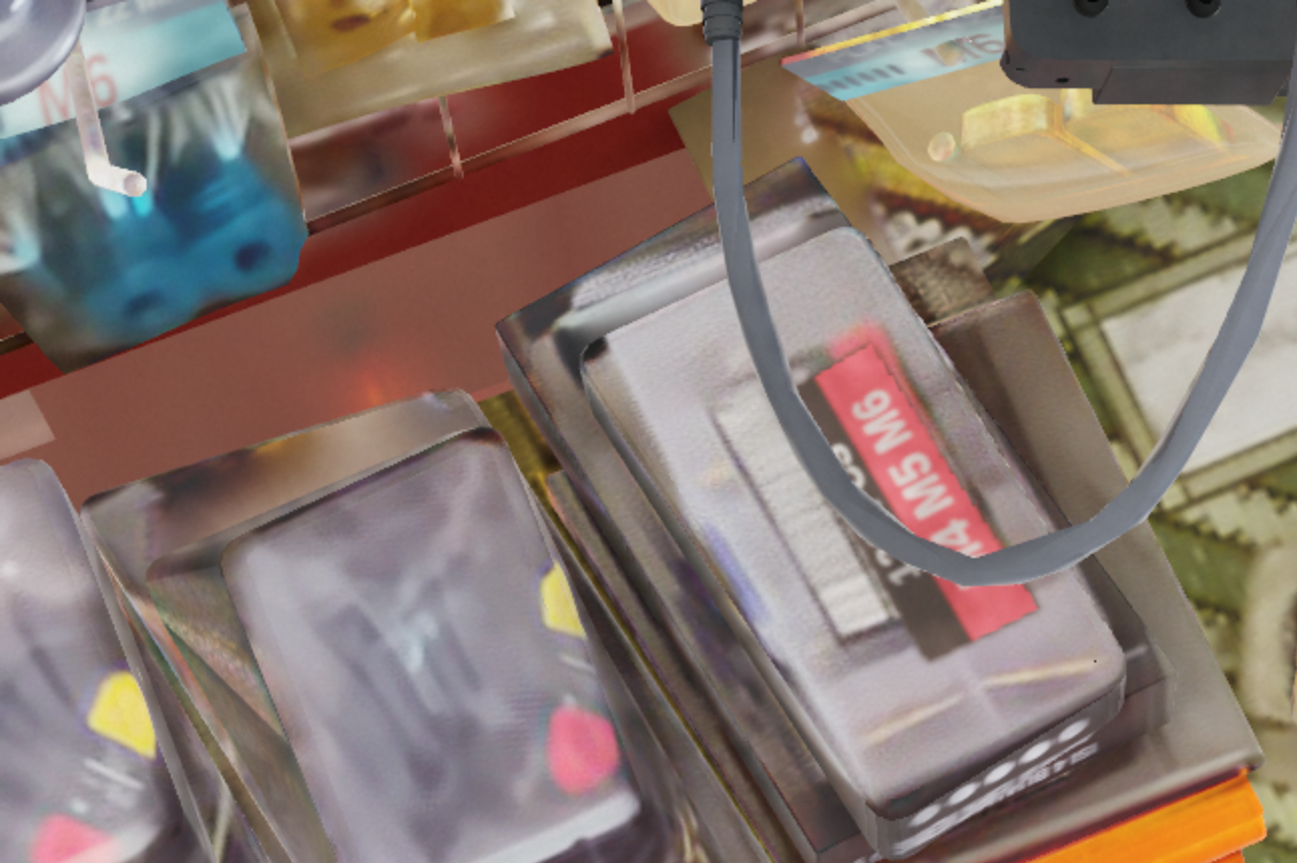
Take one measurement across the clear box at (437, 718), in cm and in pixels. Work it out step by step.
Physical size ~ 8.6 cm
Endpoints: (269, 824), (610, 611)
Size in pixels = sqrt((610 - 269)**2 + (824 - 611)**2) = 402 px
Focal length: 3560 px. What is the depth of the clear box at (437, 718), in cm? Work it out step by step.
Depth = focal length * physical size / size in pixels = 3560 * 8.6 / 402 = 76.2 cm
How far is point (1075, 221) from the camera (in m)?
1.028
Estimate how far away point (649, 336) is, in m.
0.736
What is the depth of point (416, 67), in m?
0.851
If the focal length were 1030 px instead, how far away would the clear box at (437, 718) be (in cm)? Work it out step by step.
Depth = focal length * physical size / size in pixels = 1030 * 8.6 / 402 = 22.0 cm
